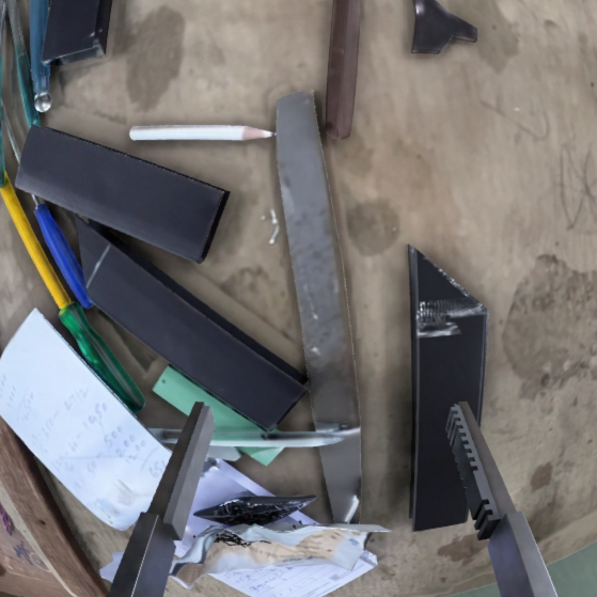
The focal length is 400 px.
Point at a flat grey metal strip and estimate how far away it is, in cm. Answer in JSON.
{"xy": [321, 238], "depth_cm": 20.2}
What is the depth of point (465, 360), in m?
0.21
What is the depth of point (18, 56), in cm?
16.3
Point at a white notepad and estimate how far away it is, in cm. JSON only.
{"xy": [64, 431], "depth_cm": 21.2}
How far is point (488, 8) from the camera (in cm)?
17.4
